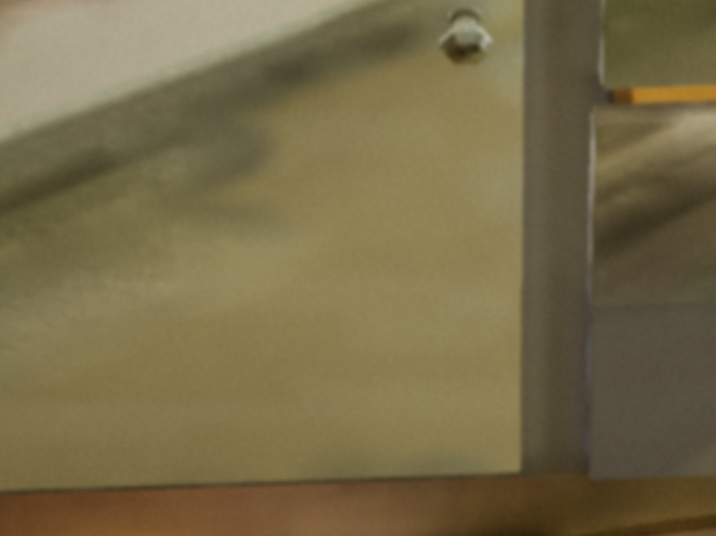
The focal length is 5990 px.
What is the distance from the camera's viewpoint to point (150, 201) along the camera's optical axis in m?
3.596

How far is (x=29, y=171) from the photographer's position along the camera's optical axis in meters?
3.564

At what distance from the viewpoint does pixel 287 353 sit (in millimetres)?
3745

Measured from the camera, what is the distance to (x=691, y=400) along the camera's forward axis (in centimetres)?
379.2

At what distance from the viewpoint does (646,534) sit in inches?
156.08

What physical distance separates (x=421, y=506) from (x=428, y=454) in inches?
5.42

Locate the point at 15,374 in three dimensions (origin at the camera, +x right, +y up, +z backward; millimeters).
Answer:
(-215, -67, -3757)

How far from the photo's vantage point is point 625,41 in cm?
344.3

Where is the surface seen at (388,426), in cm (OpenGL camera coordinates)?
(2.0, -10.1, -382.3)

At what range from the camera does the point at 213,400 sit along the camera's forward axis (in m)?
3.790

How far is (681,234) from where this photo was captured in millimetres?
3604

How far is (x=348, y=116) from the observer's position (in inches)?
138.80

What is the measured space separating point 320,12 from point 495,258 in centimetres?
28.5

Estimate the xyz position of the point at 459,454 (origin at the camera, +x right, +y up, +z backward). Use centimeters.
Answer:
(6.5, -12.0, -385.6)
